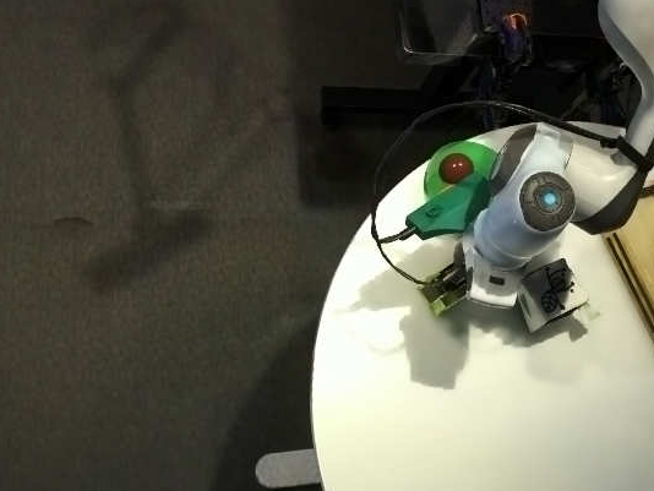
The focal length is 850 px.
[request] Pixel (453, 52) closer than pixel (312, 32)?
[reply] Yes.
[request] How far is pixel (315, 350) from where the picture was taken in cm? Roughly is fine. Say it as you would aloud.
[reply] One hundred twenty-eight centimetres.
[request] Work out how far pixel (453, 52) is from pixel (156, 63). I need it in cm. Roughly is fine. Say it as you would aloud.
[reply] One hundred two centimetres.
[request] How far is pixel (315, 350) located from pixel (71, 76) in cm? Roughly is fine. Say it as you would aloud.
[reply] One hundred twenty-four centimetres.
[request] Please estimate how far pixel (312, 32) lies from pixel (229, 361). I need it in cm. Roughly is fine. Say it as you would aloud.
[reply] Ninety-six centimetres.
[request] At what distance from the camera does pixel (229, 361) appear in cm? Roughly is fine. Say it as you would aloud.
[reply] Two hundred centimetres.
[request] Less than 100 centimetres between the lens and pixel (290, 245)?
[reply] No.
